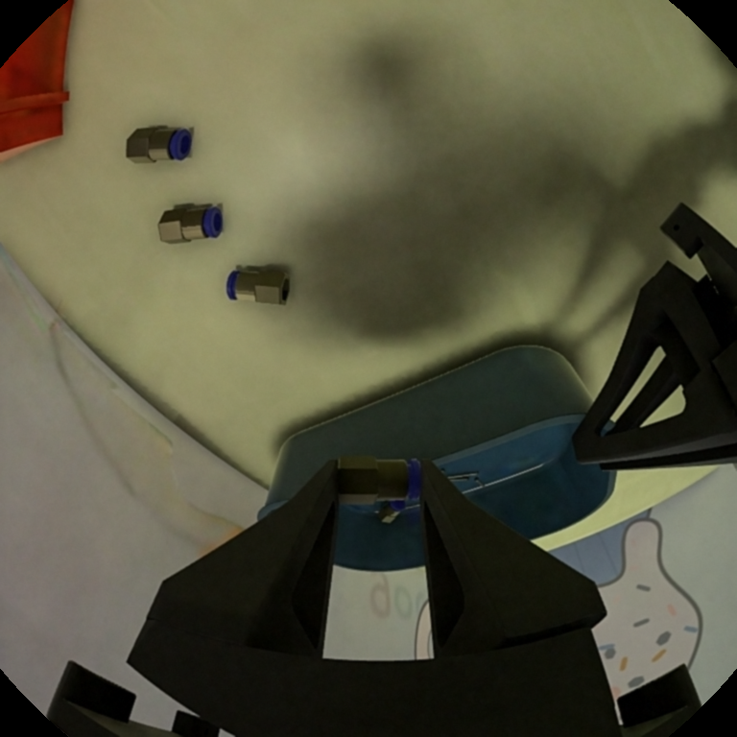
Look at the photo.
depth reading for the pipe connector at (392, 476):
10.8 cm
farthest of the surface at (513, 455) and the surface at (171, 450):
The surface at (513, 455)
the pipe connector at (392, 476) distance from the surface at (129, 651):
19.6 cm
